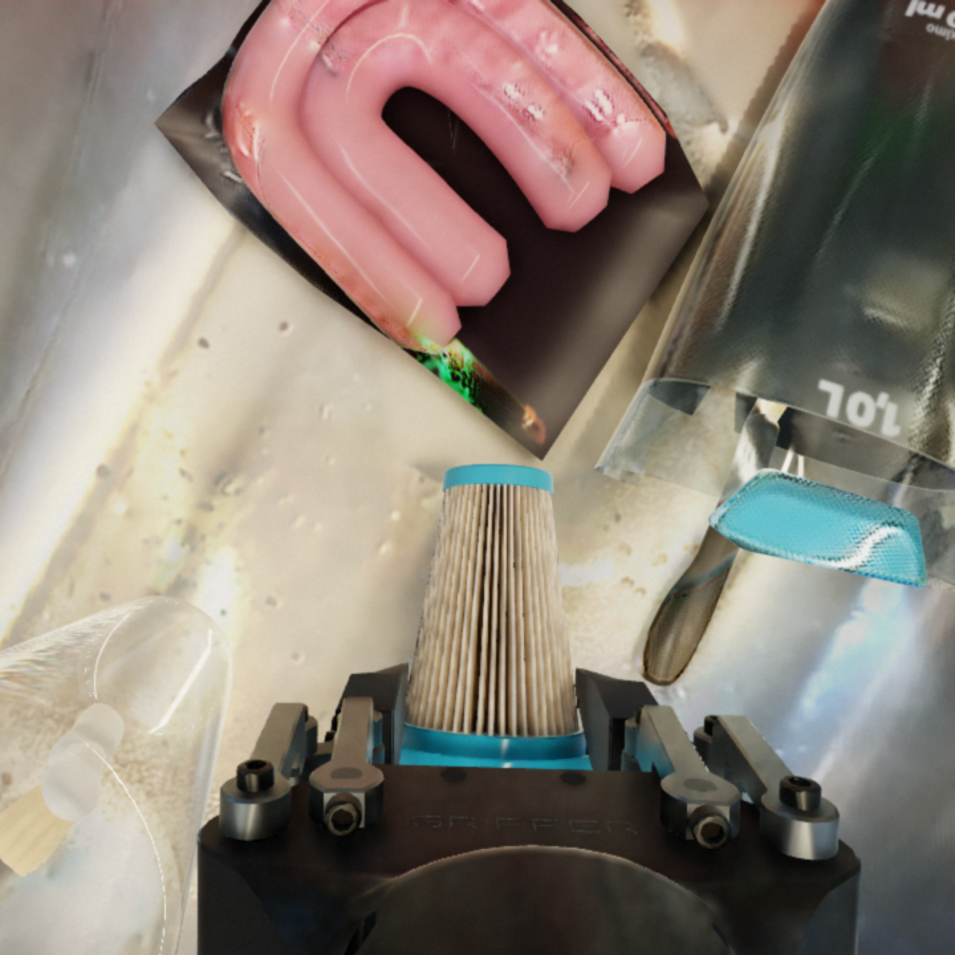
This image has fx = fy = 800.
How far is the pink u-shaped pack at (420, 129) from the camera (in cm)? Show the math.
True span ~ 15.7 cm
Edge pixels: (258, 5), (645, 302)
Span in pixels = sqrt((645 - 258)**2 + (302 - 5)**2) = 488 px
Distance from the camera = focal length * true span / span in pixels = 800 * 15.7 / 488 = 25.7 cm
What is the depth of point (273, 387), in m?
0.283
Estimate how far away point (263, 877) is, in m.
0.104
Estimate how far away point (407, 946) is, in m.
0.077
